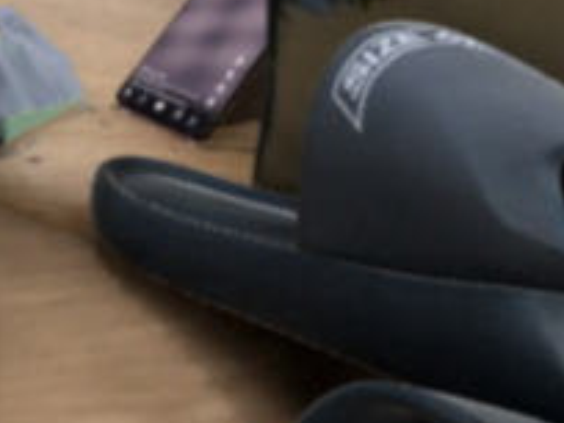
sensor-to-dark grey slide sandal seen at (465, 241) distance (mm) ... 188
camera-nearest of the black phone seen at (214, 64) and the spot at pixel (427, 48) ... spot at pixel (427, 48)
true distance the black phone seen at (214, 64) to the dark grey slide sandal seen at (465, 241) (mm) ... 351
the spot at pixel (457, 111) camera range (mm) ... 191
